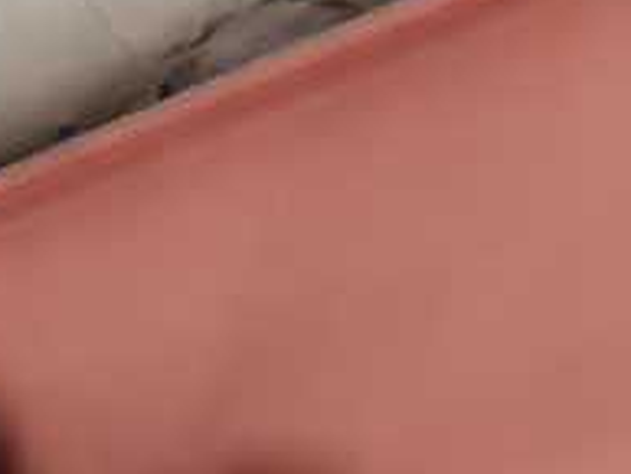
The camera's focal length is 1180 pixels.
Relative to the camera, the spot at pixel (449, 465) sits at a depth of 16.0 cm.
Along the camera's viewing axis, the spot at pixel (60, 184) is 14.6 cm out.
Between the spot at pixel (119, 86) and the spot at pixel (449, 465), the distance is 6.6 cm.
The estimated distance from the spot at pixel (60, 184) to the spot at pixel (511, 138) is 5.6 cm.
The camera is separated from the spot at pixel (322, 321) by 15.3 cm.
